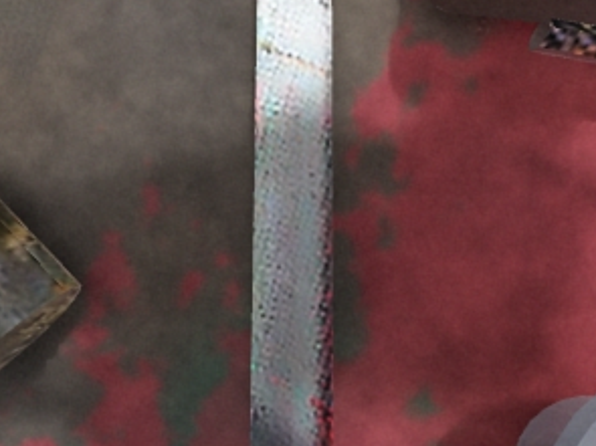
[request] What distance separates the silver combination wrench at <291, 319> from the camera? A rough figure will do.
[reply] Approximately 11 cm.
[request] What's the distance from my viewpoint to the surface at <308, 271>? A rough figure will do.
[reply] Approximately 11 cm.
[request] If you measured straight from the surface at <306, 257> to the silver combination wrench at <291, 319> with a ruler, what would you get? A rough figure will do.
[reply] Approximately 2 cm.
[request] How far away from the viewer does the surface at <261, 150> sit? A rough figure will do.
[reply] Approximately 11 cm.
